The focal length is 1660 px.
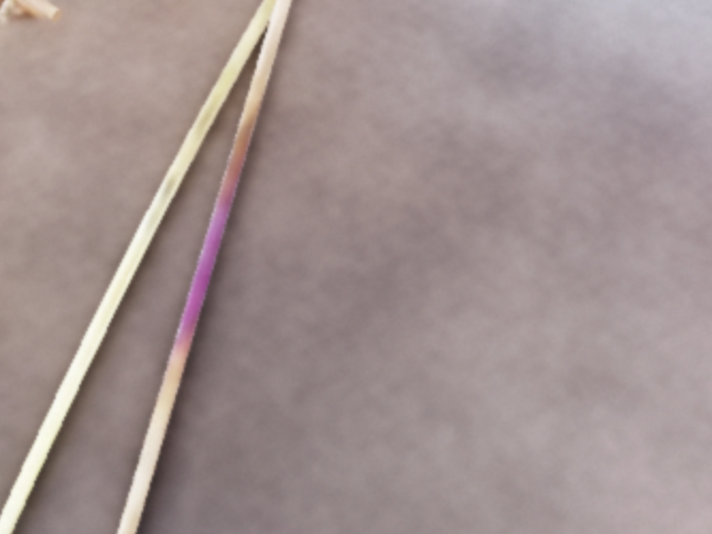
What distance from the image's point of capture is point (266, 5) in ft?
3.303

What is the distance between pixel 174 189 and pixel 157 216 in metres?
0.024

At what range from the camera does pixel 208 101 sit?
3.112ft

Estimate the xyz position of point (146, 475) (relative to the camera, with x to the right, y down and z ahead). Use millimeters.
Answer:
(-98, 98, 776)

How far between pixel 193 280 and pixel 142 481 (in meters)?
0.128

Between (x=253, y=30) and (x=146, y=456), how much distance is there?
313mm

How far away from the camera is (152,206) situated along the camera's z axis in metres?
0.892

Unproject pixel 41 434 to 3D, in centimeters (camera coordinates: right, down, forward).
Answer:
(-15.0, 8.0, 78.8)

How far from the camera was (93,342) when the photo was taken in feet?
2.715

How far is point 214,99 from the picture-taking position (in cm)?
94.9

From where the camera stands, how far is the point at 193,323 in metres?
0.840

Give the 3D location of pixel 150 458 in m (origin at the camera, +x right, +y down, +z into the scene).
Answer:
(-0.097, 0.091, 0.782)

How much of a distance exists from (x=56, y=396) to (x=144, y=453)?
5.6cm

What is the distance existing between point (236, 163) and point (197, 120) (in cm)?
4.1

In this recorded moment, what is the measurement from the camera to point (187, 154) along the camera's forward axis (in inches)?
36.18

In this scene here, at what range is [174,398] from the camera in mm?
810

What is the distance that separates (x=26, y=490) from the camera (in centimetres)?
76.8
